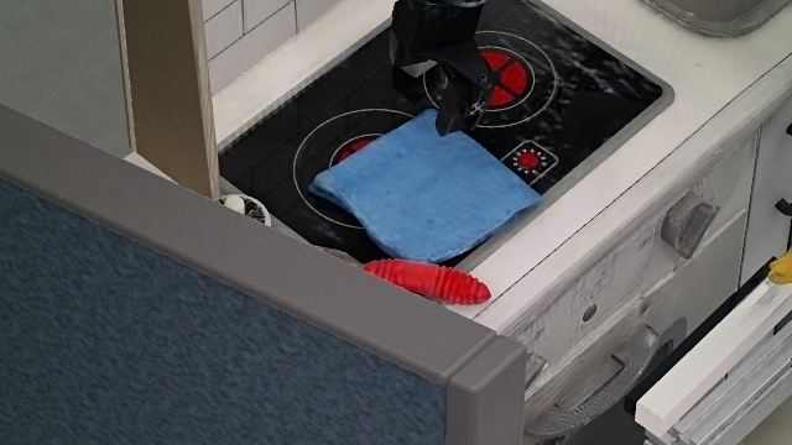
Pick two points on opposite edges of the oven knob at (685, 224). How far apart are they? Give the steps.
True size ≈ 4.0 cm
Edge pixels: (673, 248), (701, 197)
Size in the image = √((701 - 673)² + (248 - 197)²) = 58 px
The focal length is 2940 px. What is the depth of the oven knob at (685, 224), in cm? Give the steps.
Depth = focal length × true size / size in the image = 2940 × 4.0 / 58 = 202.8 cm
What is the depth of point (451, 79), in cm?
183.4
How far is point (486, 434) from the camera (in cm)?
158.9
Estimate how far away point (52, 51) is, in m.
2.779
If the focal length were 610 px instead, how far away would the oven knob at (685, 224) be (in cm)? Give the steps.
Depth = focal length × true size / size in the image = 610 × 4.0 / 58 = 42.1 cm
